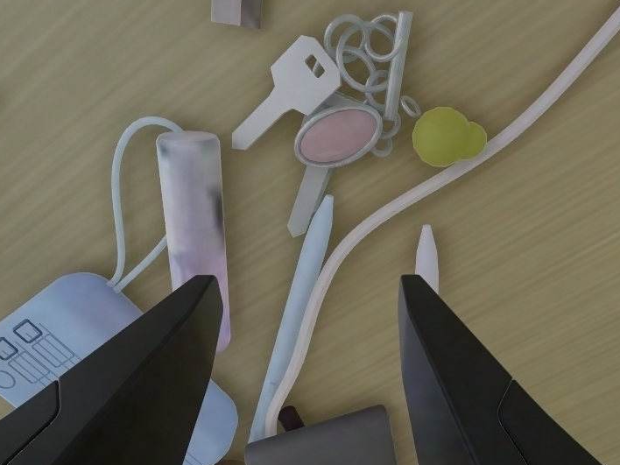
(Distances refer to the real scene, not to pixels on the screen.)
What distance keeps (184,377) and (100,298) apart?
132 mm

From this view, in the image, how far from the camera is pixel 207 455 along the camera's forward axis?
21.0cm

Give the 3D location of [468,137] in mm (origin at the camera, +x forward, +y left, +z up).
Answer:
(156, -57, 34)

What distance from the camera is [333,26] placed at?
15.3 centimetres

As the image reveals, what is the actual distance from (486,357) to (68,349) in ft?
0.593

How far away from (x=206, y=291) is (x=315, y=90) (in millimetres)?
99

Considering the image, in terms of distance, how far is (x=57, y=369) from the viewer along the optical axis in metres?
0.198

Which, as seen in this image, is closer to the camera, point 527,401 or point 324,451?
point 527,401

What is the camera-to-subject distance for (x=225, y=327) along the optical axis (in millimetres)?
198

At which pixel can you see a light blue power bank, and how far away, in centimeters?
(58,339), 19.2 centimeters

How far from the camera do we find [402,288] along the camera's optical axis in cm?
8.7

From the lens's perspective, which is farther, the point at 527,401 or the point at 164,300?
the point at 164,300

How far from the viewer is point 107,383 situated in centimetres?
6.5

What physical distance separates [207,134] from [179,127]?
0.033 feet

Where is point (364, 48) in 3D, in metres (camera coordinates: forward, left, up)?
(0.160, -0.021, 0.065)

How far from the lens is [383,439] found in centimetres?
21.7

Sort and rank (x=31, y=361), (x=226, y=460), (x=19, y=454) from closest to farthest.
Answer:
(x=19, y=454) < (x=31, y=361) < (x=226, y=460)

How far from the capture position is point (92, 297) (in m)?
0.193
